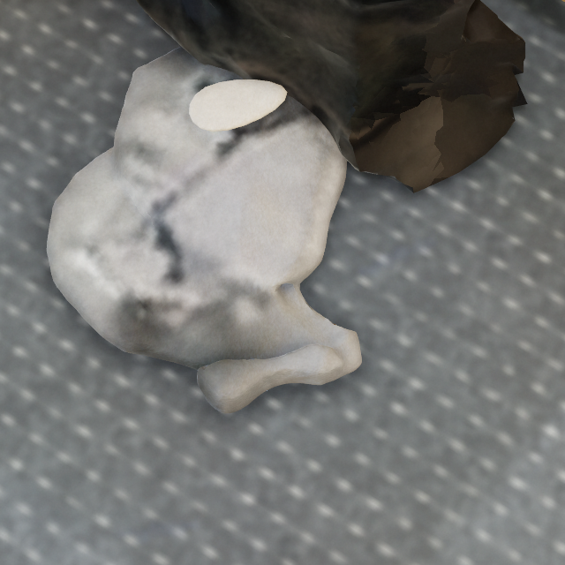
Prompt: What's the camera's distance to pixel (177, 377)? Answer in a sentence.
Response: I'd say 1.36 m.

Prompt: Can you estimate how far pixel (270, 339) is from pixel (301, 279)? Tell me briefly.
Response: 0.05 m or so.

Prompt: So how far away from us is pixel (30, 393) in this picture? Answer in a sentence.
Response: I'd estimate 1.35 m.

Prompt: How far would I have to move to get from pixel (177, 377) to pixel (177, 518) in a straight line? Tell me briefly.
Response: Around 0.11 m.

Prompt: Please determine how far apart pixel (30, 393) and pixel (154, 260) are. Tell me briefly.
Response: Roughly 0.13 m.

